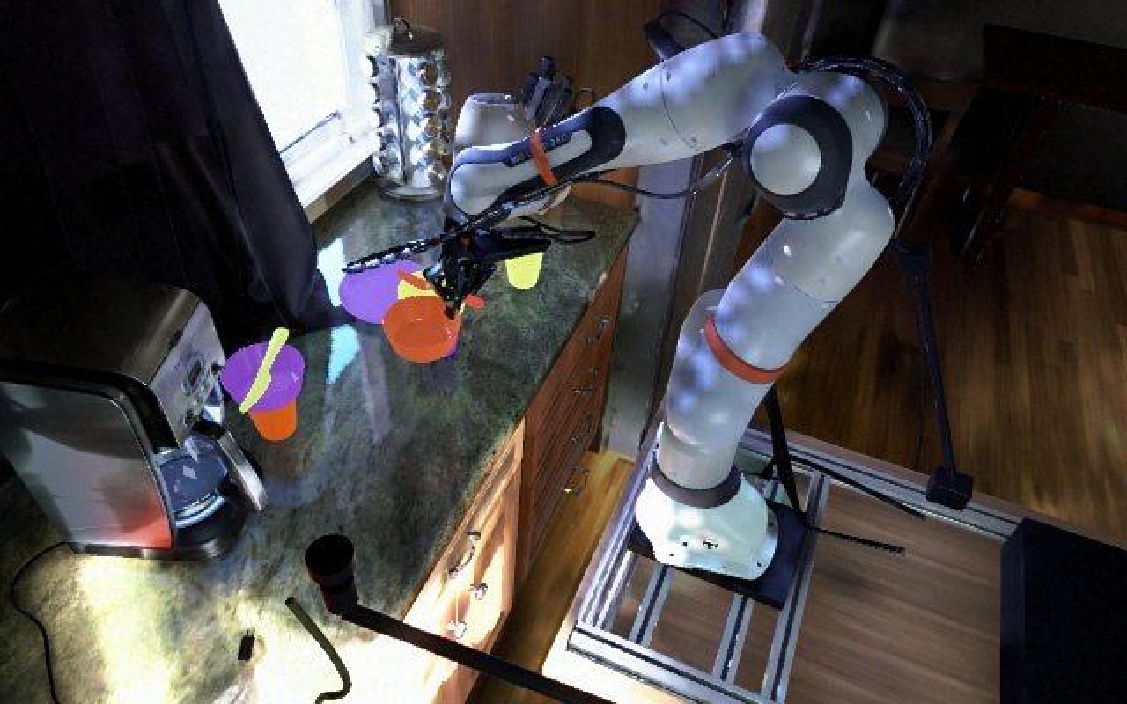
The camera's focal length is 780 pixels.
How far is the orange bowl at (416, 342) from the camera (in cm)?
120.1
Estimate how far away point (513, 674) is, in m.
0.679
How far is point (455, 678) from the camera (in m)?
1.546
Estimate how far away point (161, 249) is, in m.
1.183
